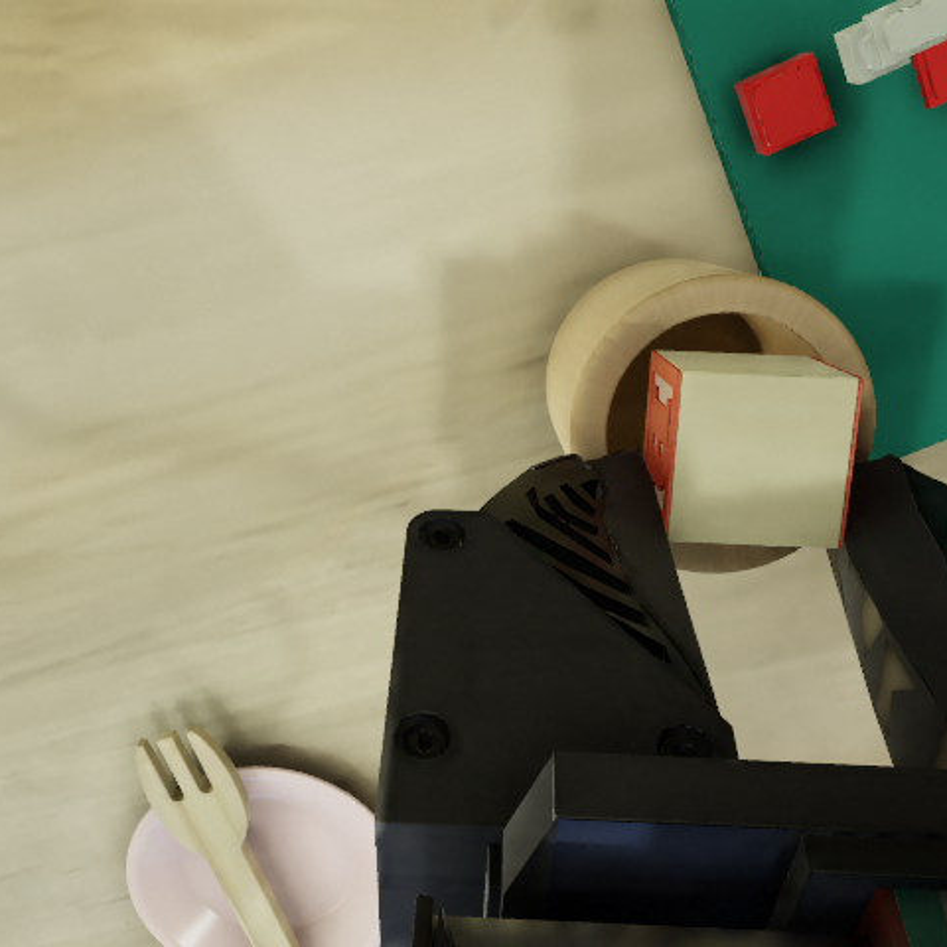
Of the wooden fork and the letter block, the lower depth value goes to the letter block.
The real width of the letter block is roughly 1.5 in.
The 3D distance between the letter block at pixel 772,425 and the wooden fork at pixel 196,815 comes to 7.8 in.
